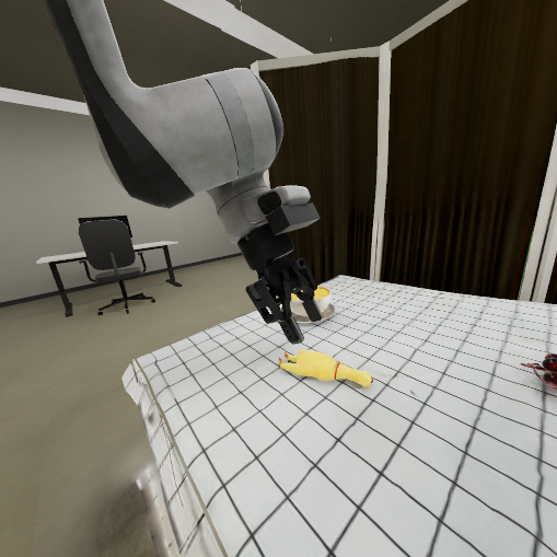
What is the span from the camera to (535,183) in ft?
1.953

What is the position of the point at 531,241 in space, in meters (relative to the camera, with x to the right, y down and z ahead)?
(0.708, -0.103, 0.629)

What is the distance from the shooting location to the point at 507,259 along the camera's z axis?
2.211ft

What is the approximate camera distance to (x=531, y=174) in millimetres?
597

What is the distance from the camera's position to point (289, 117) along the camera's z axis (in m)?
0.850

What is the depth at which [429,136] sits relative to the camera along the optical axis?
0.740 meters

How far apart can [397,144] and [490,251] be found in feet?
1.568

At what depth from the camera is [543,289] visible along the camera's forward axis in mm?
649

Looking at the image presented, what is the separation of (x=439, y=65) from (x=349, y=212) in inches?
19.31

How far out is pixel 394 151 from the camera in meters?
0.837

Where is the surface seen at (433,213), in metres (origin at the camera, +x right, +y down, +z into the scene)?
(0.549, -0.227, 0.792)

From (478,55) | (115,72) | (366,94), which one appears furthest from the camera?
(366,94)

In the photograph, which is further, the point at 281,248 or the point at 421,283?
the point at 421,283

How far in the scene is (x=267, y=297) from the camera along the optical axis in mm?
286

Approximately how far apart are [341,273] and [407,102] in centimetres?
65.5

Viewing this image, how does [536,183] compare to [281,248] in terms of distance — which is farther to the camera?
[536,183]

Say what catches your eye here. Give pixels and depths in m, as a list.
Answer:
- yellow rubber chicken [315,360]: 0.335 m

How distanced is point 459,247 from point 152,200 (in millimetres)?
912
